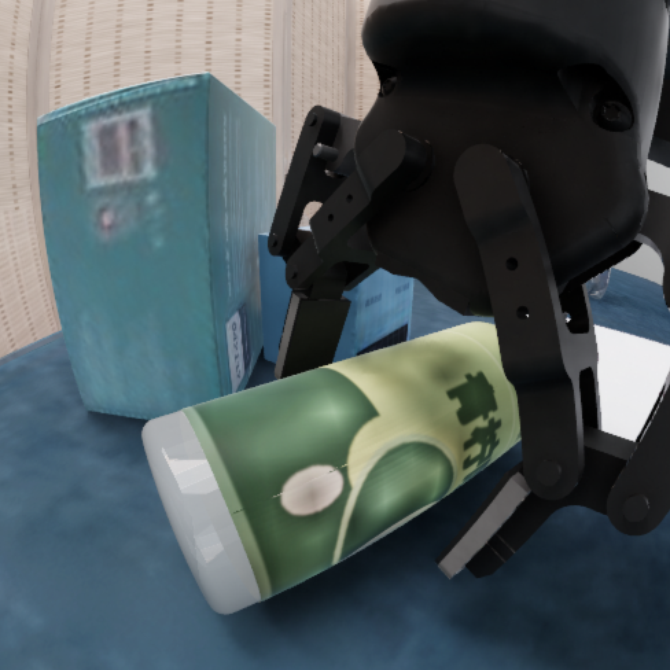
1. In terms of depth, which comes first from the camera: the green-labelled bottle at [387, 453] or the surface at [183, 197]? Use a full sentence.
Between the green-labelled bottle at [387, 453] and the surface at [183, 197], the one more in the foreground is the green-labelled bottle at [387, 453].
2. In terms of depth, which comes first from the camera: the surface at [486, 113] or the surface at [247, 321]? Use a full sentence.
Between the surface at [486, 113] and the surface at [247, 321], the one more in the foreground is the surface at [486, 113].
3. In terms of depth, which comes first from the camera: the surface at [293, 560] or the surface at [250, 290]? Use a full sentence.
Between the surface at [293, 560] and the surface at [250, 290], the one more in the foreground is the surface at [293, 560].
4. In terms of depth, which comes first from the camera: the surface at [615, 591] or the surface at [544, 422]? Use a full sentence.
Between the surface at [615, 591] and the surface at [544, 422], the one more in the foreground is the surface at [544, 422].
5. how far apart the surface at [183, 197] and the green-labelled bottle at [387, 453]
Round it. Use a full sentence.
The 3D distance between the surface at [183, 197] and the green-labelled bottle at [387, 453] comes to 12cm.
6. What is the direct line distance between the surface at [293, 560] and the surface at [486, 113]? Round it. Use a full sentence.
Taking depth into account, the surface at [293, 560] and the surface at [486, 113] are 11cm apart.
